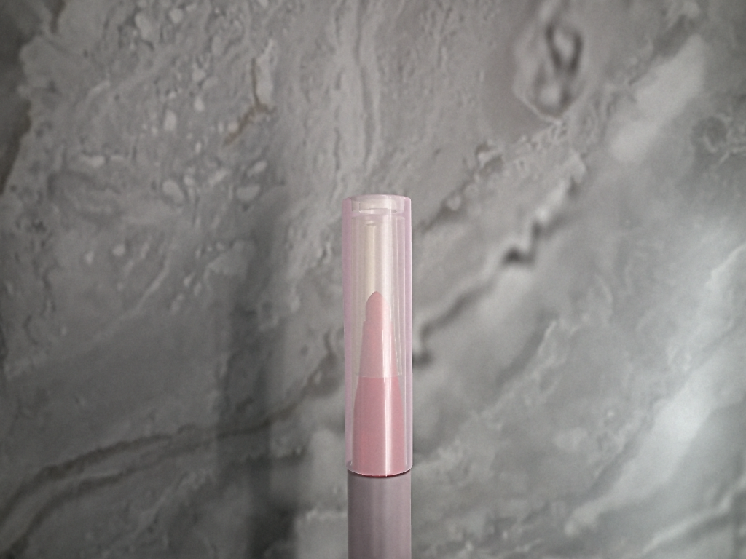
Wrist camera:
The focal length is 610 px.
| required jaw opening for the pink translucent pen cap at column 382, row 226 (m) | 0.010 |
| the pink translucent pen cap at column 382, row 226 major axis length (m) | 0.041 |
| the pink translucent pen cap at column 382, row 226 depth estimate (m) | 0.089 |
